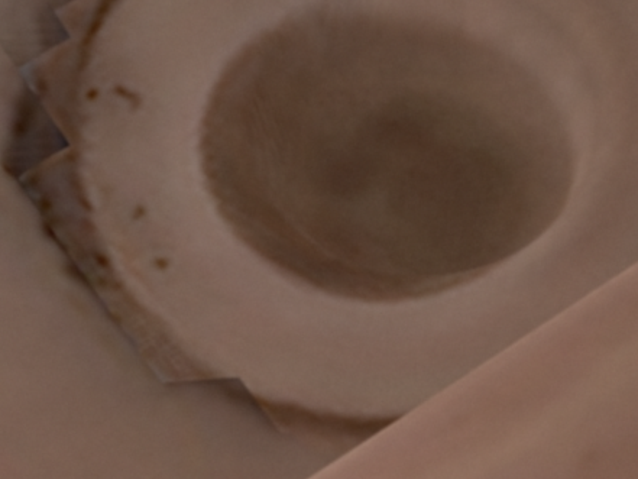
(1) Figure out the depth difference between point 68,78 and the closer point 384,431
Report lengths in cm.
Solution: 16.2
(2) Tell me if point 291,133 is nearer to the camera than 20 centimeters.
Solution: no
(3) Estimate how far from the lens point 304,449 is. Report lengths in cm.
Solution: 40.9
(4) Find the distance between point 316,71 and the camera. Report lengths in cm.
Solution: 44.3
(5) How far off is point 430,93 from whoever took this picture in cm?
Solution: 44.6
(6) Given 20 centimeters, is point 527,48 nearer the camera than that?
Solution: no
